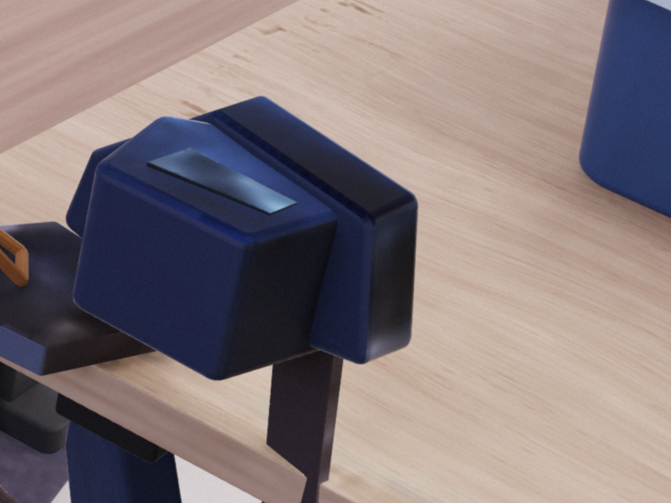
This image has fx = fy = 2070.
| the blue clamp at (251, 261) distance from lens (cm) | 41.8 |
| further back: the spot at (633, 90) or the spot at (65, 356) | spot at (633, 90) |
| the blue clamp at (251, 261) distance from the spot at (145, 235) (cm) | 2.5 |
| range to the spot at (145, 235) (cm) | 42.7 |
| the spot at (71, 368) depth value (cm) | 48.2 |
